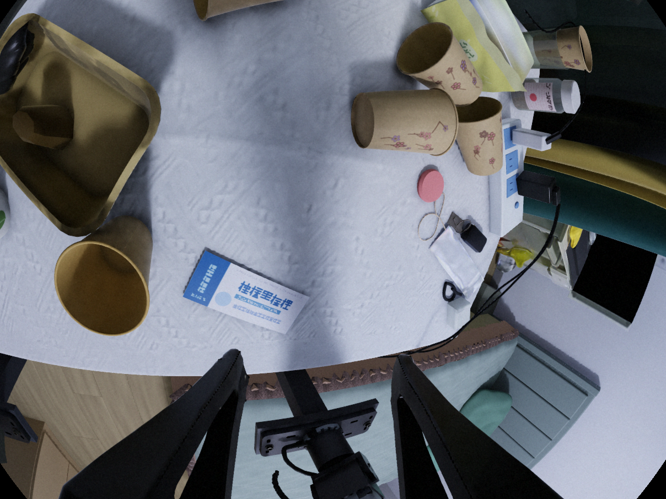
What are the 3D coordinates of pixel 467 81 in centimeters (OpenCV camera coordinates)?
(13.8, -17.0, 21.9)

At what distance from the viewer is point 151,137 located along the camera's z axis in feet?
0.431

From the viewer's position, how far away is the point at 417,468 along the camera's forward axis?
0.068 meters

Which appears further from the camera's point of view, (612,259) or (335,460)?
(612,259)

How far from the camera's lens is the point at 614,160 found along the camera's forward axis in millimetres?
399

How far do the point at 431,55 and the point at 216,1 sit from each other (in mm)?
232

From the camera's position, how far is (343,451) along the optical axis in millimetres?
321

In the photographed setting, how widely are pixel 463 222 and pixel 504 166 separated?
10.5 centimetres

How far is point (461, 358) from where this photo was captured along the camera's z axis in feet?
3.991

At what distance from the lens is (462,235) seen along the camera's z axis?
36.7 centimetres

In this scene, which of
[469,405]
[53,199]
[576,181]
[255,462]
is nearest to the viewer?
[53,199]

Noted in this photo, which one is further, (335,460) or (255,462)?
(255,462)

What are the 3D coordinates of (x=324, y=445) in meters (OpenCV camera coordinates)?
(-0.012, 0.288, 0.330)

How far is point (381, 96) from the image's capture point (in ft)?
0.662

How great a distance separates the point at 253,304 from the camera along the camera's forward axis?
267 millimetres

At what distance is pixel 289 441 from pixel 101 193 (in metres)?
0.403

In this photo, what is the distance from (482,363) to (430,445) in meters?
1.648

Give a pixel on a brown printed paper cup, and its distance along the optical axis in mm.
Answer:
[452,66], 200 mm

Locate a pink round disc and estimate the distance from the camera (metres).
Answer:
[430, 183], 0.303 metres

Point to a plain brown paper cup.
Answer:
[120, 262]
